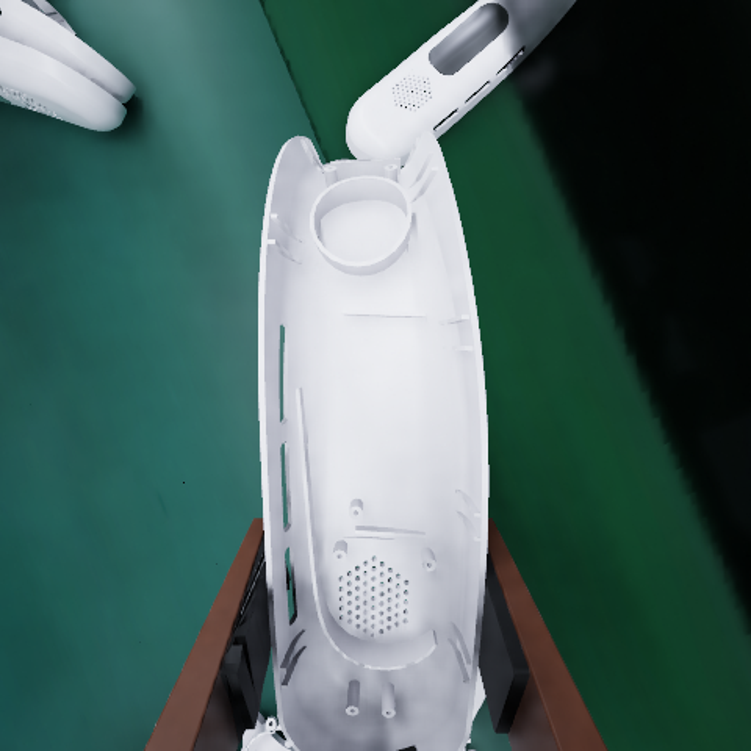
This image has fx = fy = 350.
My fingers vs the white shell at 2,72: how far apart, left to right?
[A] right: 196 millimetres
[B] left: 196 millimetres
-> B
What's the remaining forward stroke to the white shell at 2,72?
[A] 166 millimetres
[B] 88 millimetres
-> A
